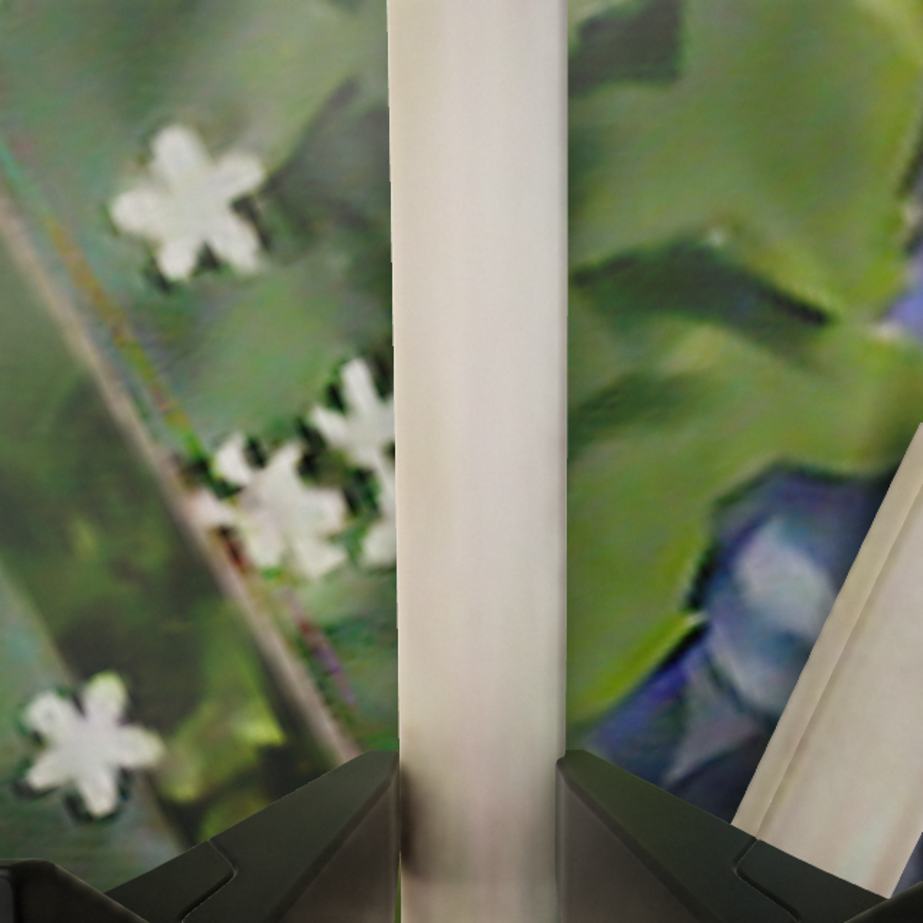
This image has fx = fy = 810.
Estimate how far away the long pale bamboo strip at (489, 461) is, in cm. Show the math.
Real size: about 1.9 cm
Edge pixels: (395, 461), (566, 461)
Apparent size = 566 - 395 = 171 px
Depth = focal length * real size / apparent size = 810 * 1.9 / 171 = 9.0 cm
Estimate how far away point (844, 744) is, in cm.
11.8
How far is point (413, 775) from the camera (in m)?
0.091
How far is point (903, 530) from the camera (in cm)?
11.3
